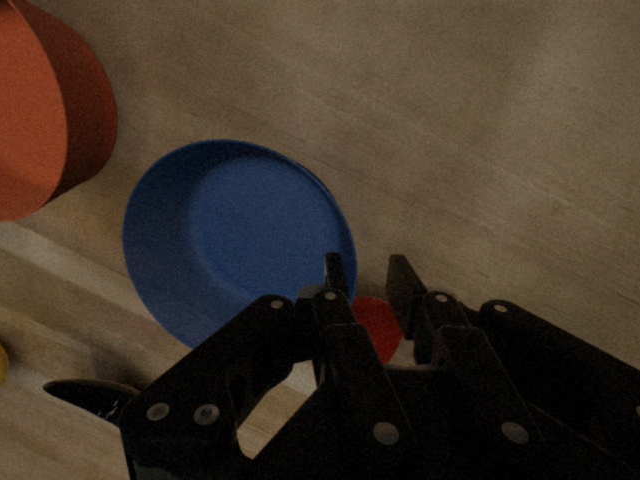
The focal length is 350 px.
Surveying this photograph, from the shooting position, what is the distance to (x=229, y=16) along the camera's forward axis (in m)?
0.18

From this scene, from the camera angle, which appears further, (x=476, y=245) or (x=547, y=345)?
(x=476, y=245)

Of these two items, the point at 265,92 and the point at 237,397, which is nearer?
the point at 237,397

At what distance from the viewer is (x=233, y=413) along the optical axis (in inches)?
2.92

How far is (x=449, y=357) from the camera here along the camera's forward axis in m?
0.09

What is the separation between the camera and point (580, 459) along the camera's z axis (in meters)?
0.07

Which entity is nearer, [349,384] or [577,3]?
[349,384]

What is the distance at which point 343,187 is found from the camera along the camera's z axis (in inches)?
7.79

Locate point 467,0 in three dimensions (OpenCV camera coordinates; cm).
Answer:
(6.7, -10.9, 15.9)

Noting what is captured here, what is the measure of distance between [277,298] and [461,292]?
13.5 cm

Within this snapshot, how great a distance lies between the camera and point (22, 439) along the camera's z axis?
331 millimetres

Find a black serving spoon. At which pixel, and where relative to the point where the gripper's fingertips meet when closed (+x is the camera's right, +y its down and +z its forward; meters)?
(102, 393), offset (-0.193, 0.107, 0.109)

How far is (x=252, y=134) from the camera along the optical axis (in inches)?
7.73

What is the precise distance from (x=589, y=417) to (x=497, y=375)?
0.05 m

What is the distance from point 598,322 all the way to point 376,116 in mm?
172

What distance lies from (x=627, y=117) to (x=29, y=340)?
0.42m

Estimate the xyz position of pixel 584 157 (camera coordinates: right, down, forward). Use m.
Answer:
(0.131, -0.041, 0.173)

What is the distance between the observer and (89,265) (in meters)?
0.25
